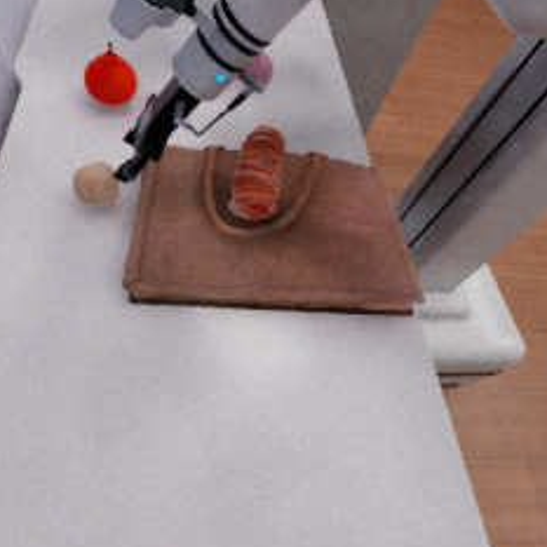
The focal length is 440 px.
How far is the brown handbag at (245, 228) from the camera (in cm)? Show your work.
Real size ≈ 36.2 cm
Edge pixels: (134, 223), (403, 236)
Size in pixels = √((403 − 134)² + (236 − 223)²) = 269 px
Distance from the camera = focal length × real size ÷ size in pixels = 440 × 36.2 ÷ 269 = 59.2 cm
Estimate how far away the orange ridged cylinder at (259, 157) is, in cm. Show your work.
Real size ≈ 13.5 cm
Edge pixels: (252, 218), (263, 124)
Size in pixels = √((263 − 252)² + (218 − 124)²) = 95 px
Distance from the camera = focal length × real size ÷ size in pixels = 440 × 13.5 ÷ 95 = 62.5 cm
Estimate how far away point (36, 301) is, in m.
0.517
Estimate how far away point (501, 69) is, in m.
0.757
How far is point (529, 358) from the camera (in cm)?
143.5
